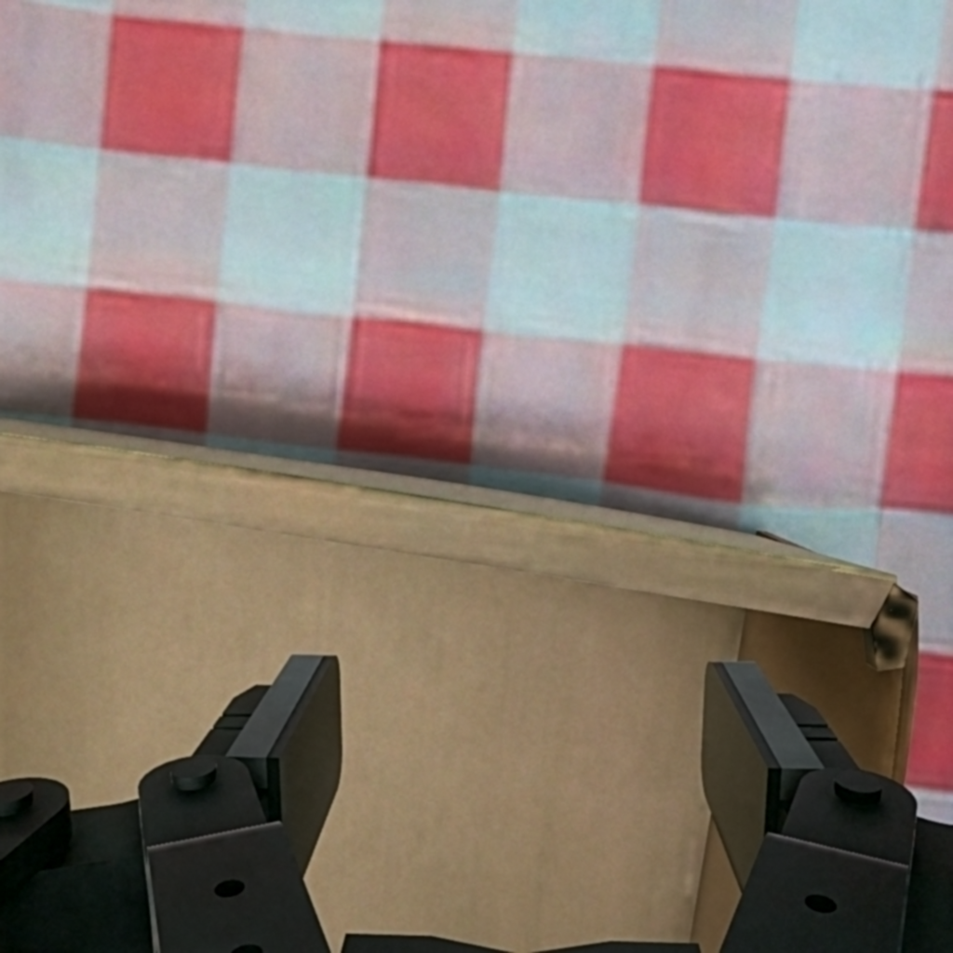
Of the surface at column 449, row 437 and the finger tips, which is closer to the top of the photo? The surface at column 449, row 437
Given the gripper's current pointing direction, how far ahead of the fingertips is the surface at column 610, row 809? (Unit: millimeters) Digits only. 131
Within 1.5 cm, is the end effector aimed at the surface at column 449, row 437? No
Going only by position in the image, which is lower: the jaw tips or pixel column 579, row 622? The jaw tips
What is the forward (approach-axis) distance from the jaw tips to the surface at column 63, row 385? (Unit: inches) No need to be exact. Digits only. 6
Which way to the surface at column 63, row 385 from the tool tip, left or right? left
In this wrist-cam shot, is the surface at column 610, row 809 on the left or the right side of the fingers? right
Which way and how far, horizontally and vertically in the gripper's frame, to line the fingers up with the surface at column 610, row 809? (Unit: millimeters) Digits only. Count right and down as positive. [28, 88]
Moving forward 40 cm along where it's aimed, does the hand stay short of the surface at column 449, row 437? No
